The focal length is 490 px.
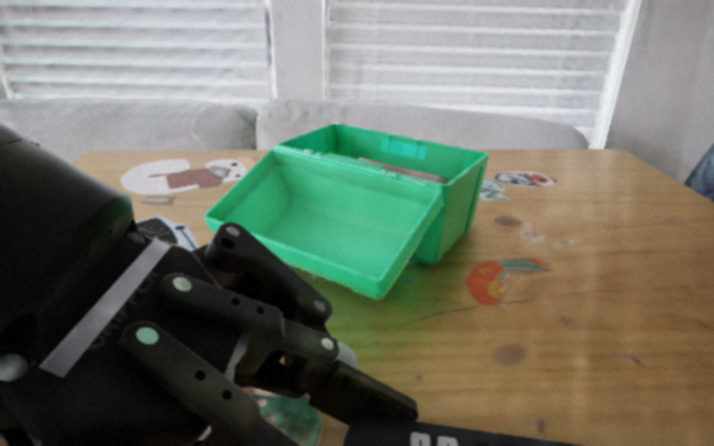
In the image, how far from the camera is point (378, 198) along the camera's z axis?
1.057 feet

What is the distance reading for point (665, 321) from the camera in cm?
28.1

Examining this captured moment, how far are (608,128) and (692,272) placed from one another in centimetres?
130.0

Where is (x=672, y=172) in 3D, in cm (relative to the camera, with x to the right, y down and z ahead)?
(98.3, -15.8, 151.3)

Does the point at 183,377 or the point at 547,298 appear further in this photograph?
the point at 547,298

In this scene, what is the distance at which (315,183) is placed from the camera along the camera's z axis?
349mm

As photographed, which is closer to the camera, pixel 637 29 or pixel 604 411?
pixel 604 411

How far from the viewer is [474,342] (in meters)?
0.26

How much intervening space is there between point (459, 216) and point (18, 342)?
0.906 ft

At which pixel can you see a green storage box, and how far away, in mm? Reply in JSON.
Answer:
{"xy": [310, 180], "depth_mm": 350}

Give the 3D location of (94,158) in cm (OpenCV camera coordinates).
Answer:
(-27.3, -6.7, 50.6)

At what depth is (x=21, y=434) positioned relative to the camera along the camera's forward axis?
0.388ft

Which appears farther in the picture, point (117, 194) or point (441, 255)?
point (441, 255)

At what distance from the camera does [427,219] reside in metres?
0.28

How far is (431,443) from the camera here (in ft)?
0.58

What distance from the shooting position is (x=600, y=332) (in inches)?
10.65

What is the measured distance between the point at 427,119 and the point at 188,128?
0.66 metres

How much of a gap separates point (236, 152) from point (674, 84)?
1394 mm
